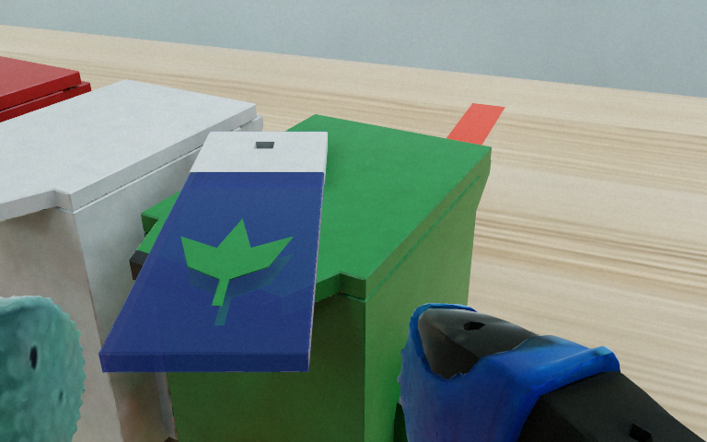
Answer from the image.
(1) What's the range from the camera to the spot at (550, 263), in mm?
Solution: 254
(2) What is the distance between the camera and the spot at (272, 430), in mm?
Solution: 132
(3) From this vantage point, how far off is the spot at (146, 59), in mm?
Solution: 507
(4) How far away does the spot at (81, 363) sit from the point where this was shot, in mm?
Solution: 89
